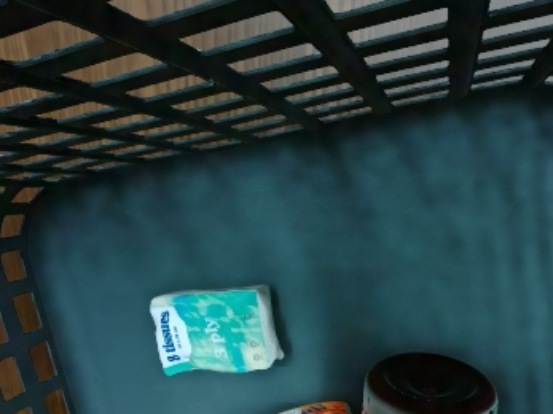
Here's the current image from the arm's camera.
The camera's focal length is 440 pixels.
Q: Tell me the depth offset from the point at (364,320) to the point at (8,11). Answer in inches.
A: -6.5
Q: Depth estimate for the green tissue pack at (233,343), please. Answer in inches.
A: 10.1
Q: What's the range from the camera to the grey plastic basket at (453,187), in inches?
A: 8.9
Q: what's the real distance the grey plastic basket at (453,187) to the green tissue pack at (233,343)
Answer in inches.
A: 6.0
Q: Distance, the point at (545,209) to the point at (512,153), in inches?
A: 1.3
